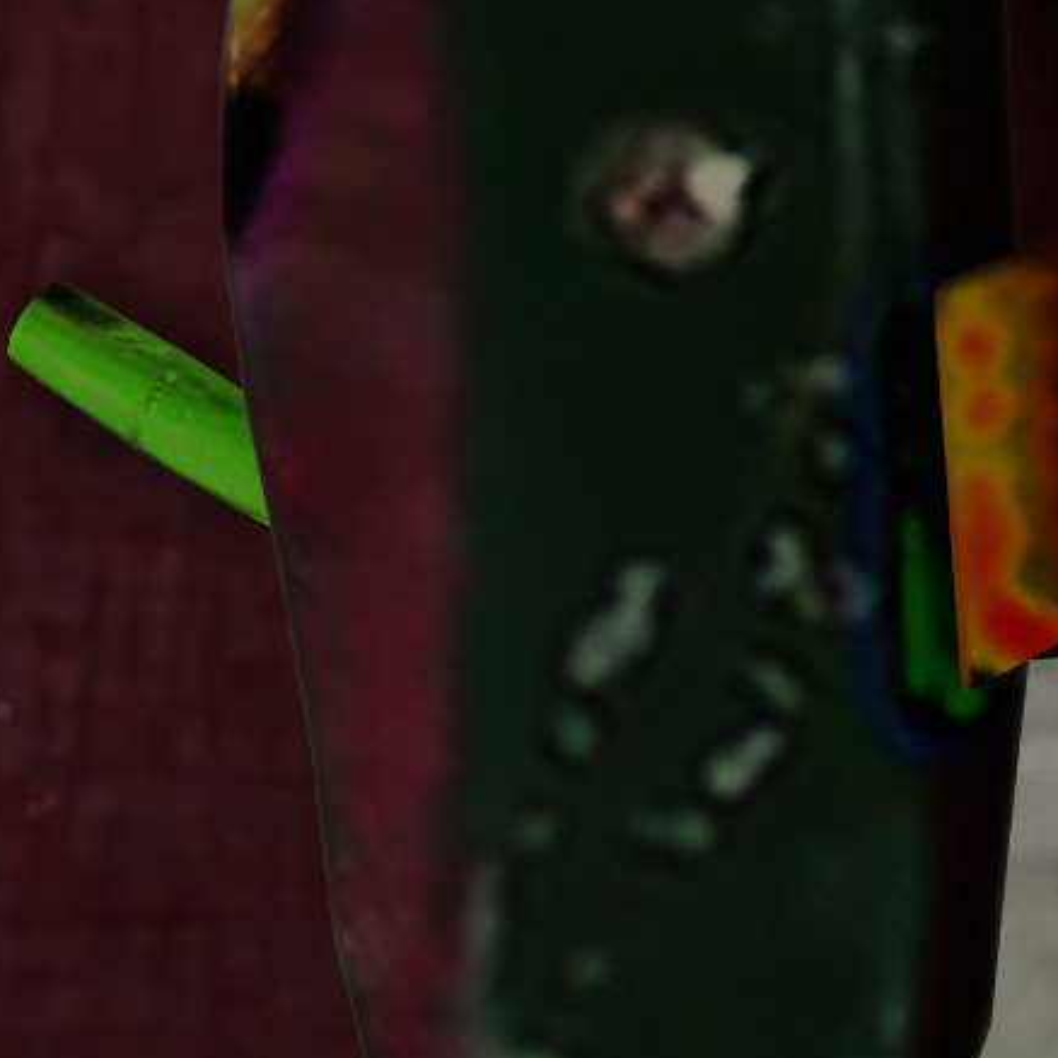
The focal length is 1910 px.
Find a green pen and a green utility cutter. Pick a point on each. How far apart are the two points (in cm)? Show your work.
Green pen: at (134, 390), depth ≈ 24.1 cm
Green utility cutter: at (624, 518), depth ≈ 11.5 cm
Gap in the image plane ≈ 7.1 cm
Depth gap = 24.1 − 11.5 = 12.6 cm
Distance = √(gap in the image plane² + depth gap²) = √(7.1² + 12.6²) = 14.5 cm
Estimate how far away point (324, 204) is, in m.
0.12
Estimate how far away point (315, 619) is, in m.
0.12
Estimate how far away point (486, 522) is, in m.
0.12
